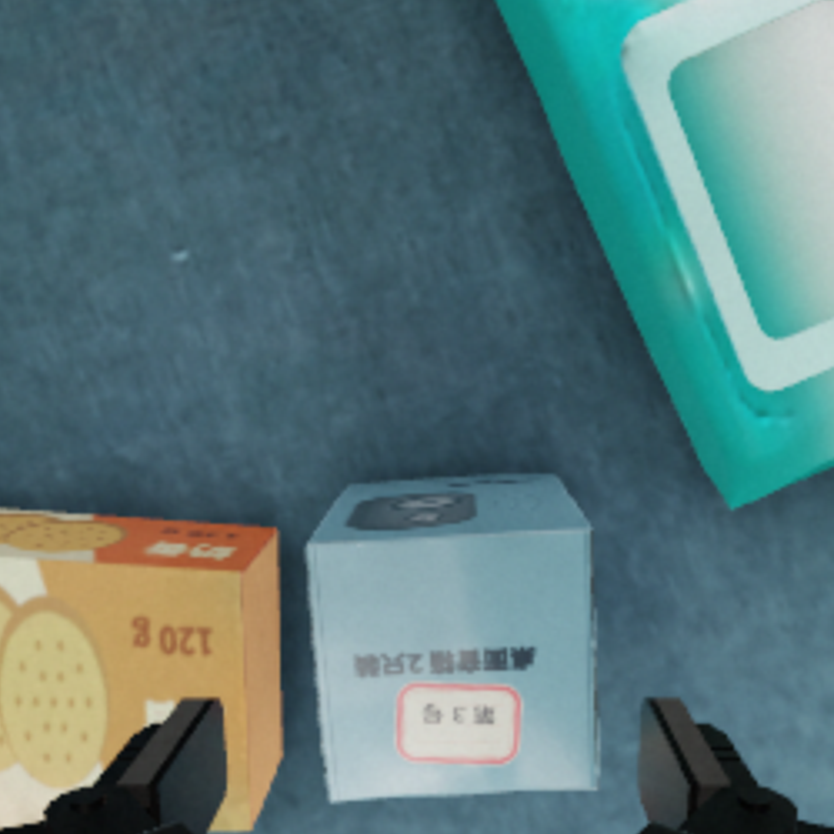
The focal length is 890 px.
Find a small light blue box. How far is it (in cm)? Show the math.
Position in the image: (492, 598)
Endpoints: (313, 643), (597, 629)
Apparent size = √((597 − 313)² + (643 − 629)²) = 284 px
Real size ≈ 7.1 cm
Depth = focal length × real size ÷ apparent size = 890 × 7.1 ÷ 284 = 22.2 cm
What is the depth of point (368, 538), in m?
0.22
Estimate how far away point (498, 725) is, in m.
0.23
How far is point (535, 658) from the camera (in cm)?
22.2
